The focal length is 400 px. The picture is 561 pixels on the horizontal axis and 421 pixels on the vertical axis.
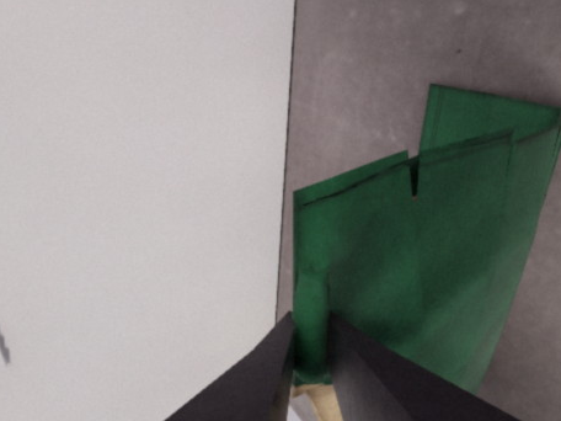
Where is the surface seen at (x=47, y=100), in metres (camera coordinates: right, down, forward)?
(-0.268, -0.126, 0.464)

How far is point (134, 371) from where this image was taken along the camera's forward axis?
0.72 m

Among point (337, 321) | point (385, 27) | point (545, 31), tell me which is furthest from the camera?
point (385, 27)

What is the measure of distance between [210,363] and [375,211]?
2.479ft

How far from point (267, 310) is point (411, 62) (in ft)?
1.93

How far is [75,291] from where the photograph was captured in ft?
1.93

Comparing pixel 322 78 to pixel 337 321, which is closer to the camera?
pixel 337 321

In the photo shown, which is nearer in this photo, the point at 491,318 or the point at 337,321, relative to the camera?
the point at 337,321

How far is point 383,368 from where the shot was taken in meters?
0.10

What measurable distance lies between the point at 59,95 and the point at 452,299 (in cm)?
46.5

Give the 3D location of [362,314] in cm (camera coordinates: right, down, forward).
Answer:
(3.6, 4.6, 17.8)

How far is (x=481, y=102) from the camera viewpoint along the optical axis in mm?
393

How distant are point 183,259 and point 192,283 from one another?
59 millimetres

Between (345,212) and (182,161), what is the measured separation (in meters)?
0.47

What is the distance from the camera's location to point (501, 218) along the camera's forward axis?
9.46 inches

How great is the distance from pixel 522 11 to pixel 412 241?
11.37 inches

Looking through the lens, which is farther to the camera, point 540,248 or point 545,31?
point 540,248

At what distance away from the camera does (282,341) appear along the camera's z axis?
120 millimetres

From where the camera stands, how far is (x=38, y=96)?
45.8cm

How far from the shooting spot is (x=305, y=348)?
0.443 feet

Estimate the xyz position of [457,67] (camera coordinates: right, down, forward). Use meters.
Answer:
(0.180, -0.146, 0.409)

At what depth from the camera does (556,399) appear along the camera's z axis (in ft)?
1.34

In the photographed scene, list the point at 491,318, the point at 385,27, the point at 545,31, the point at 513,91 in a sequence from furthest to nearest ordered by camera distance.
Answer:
the point at 385,27, the point at 513,91, the point at 545,31, the point at 491,318
